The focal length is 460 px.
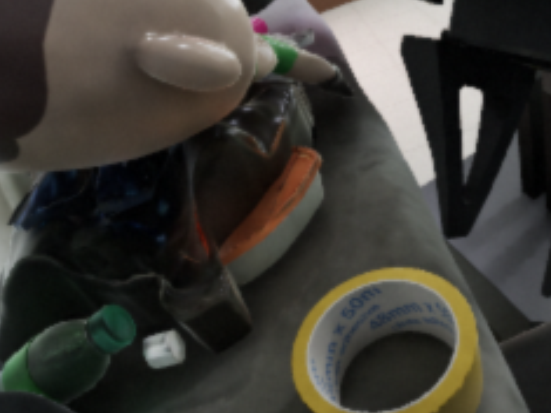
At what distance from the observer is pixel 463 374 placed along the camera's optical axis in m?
0.186

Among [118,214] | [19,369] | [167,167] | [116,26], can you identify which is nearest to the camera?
[116,26]

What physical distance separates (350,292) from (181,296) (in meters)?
0.127

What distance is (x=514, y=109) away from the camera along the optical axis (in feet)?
0.545

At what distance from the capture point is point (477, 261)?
40.02 inches

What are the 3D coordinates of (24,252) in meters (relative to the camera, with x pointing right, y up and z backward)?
(-0.226, -0.039, -0.368)

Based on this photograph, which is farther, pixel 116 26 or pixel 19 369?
pixel 19 369

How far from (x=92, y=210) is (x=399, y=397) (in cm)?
29.9

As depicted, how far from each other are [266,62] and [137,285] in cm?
24.8

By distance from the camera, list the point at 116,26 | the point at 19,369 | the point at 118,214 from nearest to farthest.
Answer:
the point at 116,26 < the point at 19,369 < the point at 118,214

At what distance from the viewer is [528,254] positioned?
96.3 cm

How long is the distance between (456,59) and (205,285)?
239 mm

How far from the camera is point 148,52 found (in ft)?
0.793

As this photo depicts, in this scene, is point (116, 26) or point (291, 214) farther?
point (291, 214)

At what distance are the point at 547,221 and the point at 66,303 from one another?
1.073 metres

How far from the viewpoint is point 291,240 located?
1.257 feet

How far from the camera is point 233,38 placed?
11.68 inches

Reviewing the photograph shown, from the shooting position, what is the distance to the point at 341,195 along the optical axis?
1.373ft

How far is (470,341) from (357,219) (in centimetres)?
19.2

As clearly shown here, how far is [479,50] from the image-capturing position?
0.478ft

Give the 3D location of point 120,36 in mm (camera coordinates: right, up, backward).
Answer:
(-90, 99, -242)

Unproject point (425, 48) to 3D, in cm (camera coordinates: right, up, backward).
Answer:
(4.9, 5.3, -14.0)
